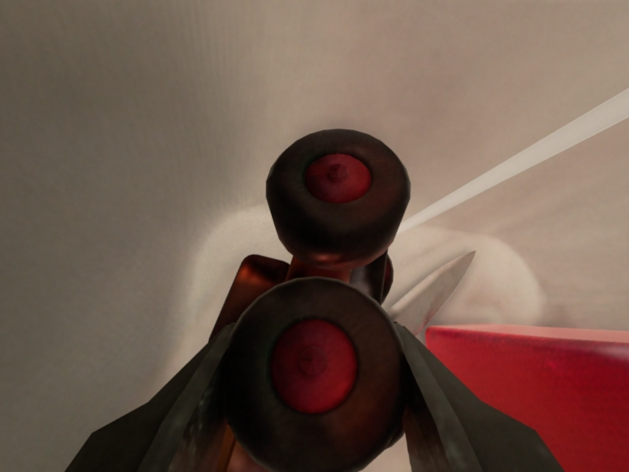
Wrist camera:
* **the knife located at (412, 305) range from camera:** 7.0 inches
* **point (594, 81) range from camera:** 3.8 inches
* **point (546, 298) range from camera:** 8.2 inches
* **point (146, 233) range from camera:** 4.5 inches
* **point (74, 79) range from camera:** 2.7 inches
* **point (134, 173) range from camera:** 3.9 inches
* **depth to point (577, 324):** 7.5 inches
